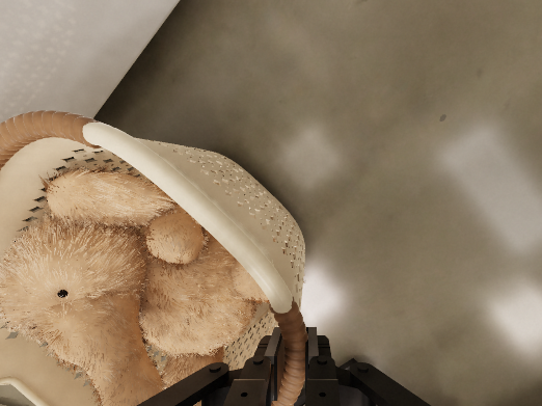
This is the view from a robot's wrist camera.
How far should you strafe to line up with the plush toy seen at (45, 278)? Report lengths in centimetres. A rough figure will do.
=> 17 centimetres left
